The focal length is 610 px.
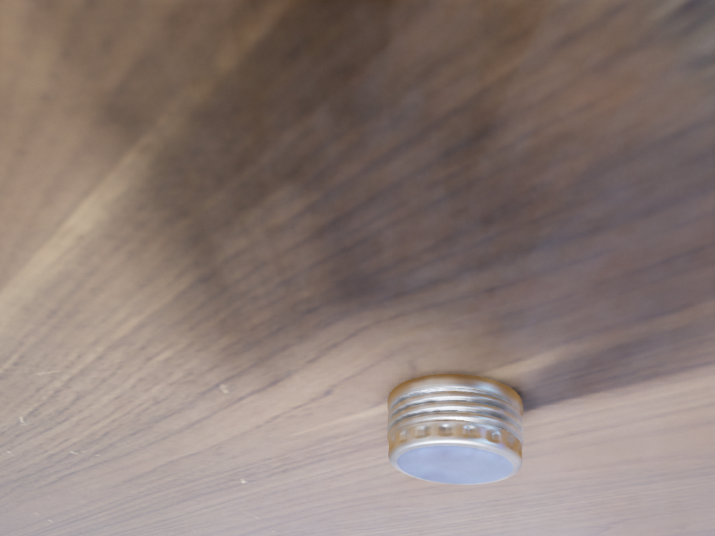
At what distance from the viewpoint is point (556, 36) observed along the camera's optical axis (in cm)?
8.3

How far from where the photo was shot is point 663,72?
8.6cm

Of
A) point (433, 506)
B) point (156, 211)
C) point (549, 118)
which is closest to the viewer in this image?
point (549, 118)

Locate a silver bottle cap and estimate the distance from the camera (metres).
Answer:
(488, 412), 0.163 metres

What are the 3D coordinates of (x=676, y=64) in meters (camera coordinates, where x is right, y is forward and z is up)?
(0.044, 0.085, 0.028)

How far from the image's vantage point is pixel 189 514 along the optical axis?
1.107 ft

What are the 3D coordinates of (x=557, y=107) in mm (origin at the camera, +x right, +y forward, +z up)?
(30, 92, 24)

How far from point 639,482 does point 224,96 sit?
209mm

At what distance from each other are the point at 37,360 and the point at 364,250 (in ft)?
0.398

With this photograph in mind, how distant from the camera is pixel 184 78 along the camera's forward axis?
9.4 centimetres

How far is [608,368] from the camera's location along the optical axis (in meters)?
0.157

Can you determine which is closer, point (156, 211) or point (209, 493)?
point (156, 211)

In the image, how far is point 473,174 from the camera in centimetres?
10.5

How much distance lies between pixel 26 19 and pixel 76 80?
11mm

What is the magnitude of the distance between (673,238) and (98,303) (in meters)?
0.132

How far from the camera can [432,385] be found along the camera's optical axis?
0.167 m

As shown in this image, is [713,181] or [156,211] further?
[156,211]

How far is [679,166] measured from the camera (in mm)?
100
